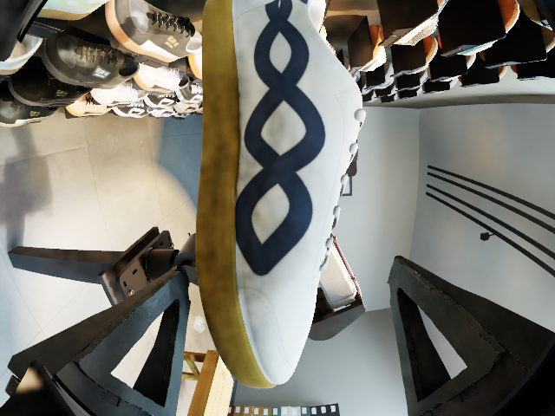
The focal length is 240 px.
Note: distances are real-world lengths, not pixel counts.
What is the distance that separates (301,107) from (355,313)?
1.258 feet

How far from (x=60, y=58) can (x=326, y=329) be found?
0.704 meters

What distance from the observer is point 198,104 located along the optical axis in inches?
48.35

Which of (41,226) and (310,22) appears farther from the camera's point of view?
(41,226)

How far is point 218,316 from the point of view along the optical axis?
3.57 inches

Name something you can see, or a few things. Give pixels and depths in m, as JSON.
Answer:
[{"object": "dark gray sneaker", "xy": [150, 35], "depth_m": 0.284}, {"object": "white sneaker", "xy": [293, 83], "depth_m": 0.105}]

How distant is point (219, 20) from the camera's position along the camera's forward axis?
0.352ft

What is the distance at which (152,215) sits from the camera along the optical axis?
148.4 centimetres

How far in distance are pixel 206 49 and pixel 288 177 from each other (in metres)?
0.089

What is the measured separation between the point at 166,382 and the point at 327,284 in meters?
0.345

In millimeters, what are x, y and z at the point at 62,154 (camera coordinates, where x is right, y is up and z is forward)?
(-923, 229, 716)

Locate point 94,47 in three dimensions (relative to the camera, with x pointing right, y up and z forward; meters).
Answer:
(-0.359, 0.315, 0.292)

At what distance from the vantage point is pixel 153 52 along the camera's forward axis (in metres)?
0.344

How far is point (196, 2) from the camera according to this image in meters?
0.352

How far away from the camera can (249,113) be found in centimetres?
11.2

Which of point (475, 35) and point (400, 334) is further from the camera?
point (475, 35)

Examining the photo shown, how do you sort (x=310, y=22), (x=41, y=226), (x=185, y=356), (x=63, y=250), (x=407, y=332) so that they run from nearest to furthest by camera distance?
1. (x=407, y=332)
2. (x=310, y=22)
3. (x=63, y=250)
4. (x=41, y=226)
5. (x=185, y=356)

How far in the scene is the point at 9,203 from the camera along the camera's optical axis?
1.455 ft
